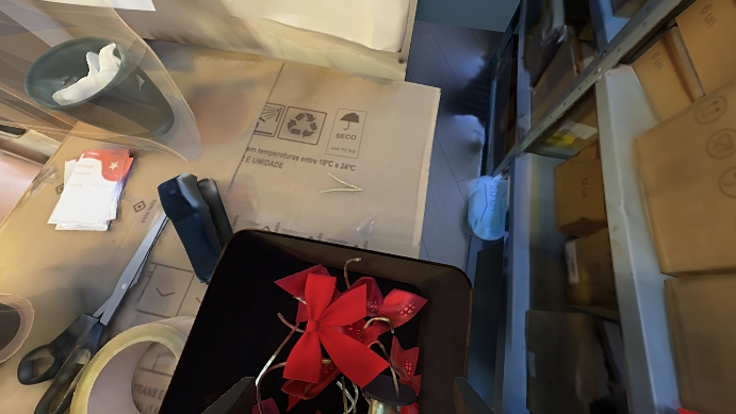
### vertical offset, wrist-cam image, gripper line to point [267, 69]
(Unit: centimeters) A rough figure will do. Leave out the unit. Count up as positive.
23

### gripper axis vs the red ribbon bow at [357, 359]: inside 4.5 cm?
no

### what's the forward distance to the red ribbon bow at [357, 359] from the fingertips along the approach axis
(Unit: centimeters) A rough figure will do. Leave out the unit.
10

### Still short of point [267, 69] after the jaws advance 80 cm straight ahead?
no

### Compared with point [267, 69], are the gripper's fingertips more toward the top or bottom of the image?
bottom

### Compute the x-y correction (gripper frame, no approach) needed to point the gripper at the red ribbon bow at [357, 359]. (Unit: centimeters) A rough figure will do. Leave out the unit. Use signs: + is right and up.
-1, -8

